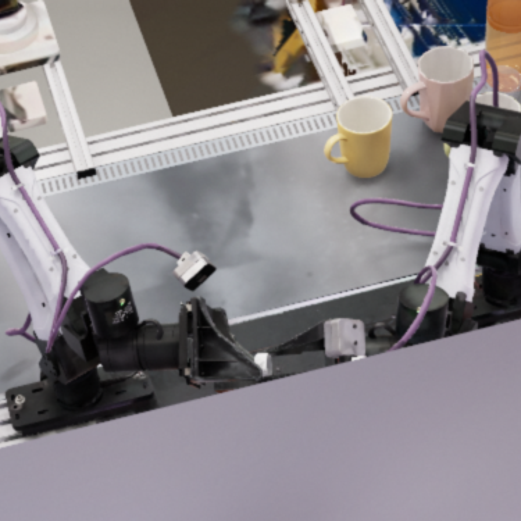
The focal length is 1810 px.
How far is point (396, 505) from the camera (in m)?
1.456
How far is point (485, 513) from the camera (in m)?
1.494
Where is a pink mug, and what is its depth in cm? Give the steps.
Pixel: (446, 89)
Edge pixels: (423, 121), (458, 48)
Apparent size = √((458 − 423)² + (121 − 48)²) = 81 px
Actual size ≈ 12.0 cm
Distance = focal length × actual size / apparent size = 1810 × 12.0 / 81 = 268.1 cm
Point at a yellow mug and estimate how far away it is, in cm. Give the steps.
Pixel: (353, 135)
Edge pixels: (350, 172), (376, 97)
Apparent size = √((376 − 350)² + (172 − 97)²) = 79 px
Actual size ≈ 11.7 cm
Distance = focal length × actual size / apparent size = 1810 × 11.7 / 79 = 268.1 cm
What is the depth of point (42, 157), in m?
2.861
